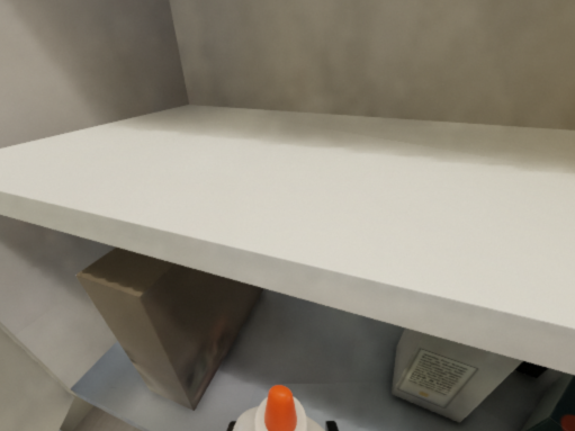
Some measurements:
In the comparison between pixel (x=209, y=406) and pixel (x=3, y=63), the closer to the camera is pixel (x=3, y=63).
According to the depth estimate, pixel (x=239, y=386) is 25 centimetres from the camera.
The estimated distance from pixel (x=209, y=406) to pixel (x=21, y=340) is 17 centimetres.
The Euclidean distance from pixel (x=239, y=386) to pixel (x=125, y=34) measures 37 centimetres.
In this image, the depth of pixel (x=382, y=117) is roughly 29 centimetres.
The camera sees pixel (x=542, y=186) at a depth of 13 centimetres.
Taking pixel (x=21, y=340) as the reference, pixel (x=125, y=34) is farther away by 6 centimetres.
